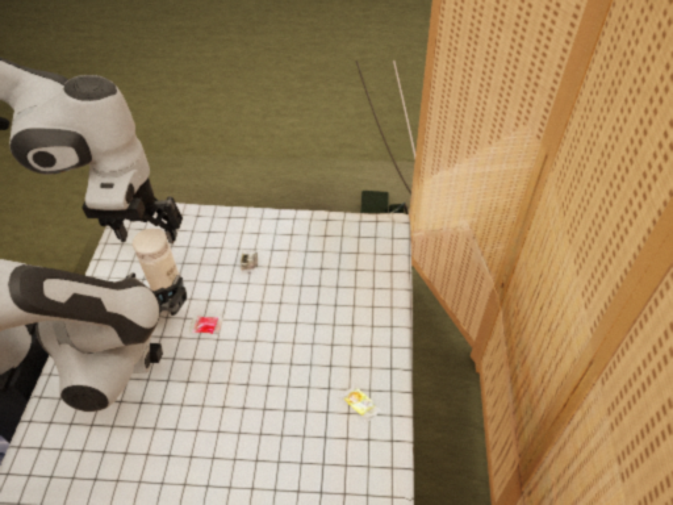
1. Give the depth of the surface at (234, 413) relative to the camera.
1.07 meters
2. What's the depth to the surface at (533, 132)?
1.28 meters
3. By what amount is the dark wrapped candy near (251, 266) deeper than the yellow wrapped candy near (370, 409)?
0.22 meters
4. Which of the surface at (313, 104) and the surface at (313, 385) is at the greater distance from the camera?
the surface at (313, 104)
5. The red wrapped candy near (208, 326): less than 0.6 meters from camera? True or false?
false
